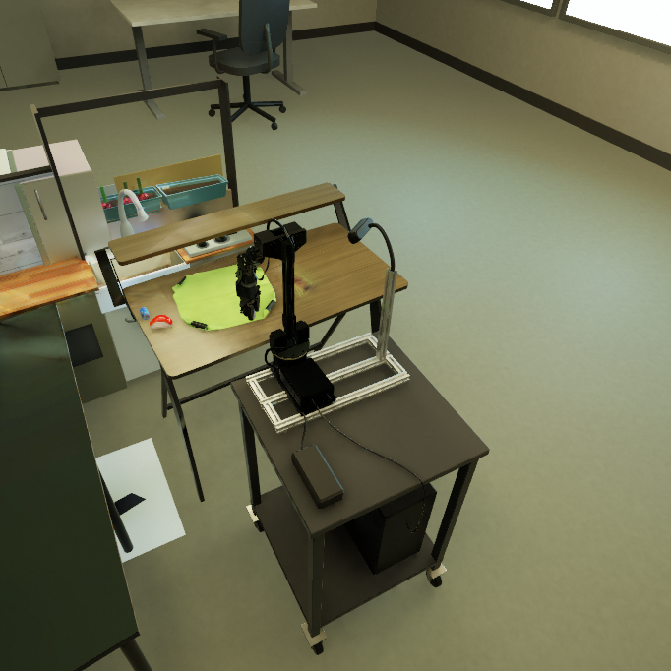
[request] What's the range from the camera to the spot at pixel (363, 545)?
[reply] About 1.63 metres
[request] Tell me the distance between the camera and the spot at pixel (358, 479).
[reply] About 1.23 metres
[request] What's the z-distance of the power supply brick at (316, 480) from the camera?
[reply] About 1.18 metres
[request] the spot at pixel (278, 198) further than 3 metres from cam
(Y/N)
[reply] N
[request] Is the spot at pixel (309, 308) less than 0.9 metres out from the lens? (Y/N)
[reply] N
